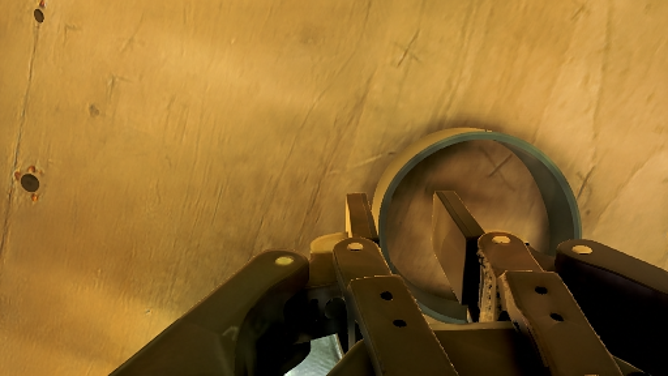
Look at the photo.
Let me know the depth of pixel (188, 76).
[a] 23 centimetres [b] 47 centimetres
a
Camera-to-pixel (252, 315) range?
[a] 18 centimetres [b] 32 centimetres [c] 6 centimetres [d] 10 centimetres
d
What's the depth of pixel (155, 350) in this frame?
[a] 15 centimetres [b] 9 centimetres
b
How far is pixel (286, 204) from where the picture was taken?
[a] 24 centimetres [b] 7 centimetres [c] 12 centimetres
a
